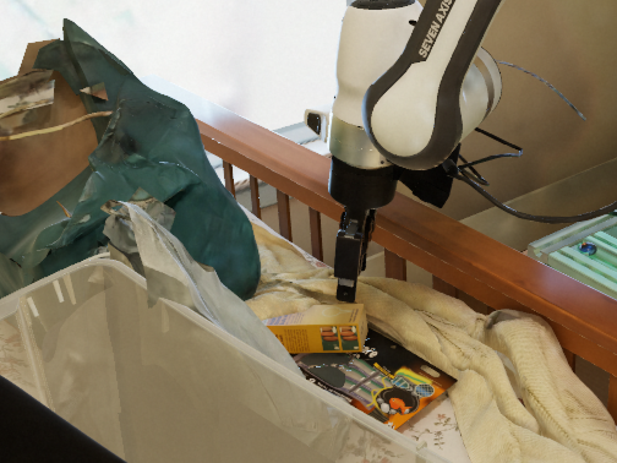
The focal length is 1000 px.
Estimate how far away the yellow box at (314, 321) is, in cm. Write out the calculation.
Physical span ≈ 6.0 cm
Endpoints: (314, 305), (315, 352)
Span in the image = √((315 - 314)² + (352 - 305)²) = 47 px
Depth = focal length · physical span / span in the image = 1000 · 6.0 / 47 = 127.7 cm
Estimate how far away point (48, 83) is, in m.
1.262
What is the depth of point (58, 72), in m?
1.300
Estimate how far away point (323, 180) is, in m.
1.432
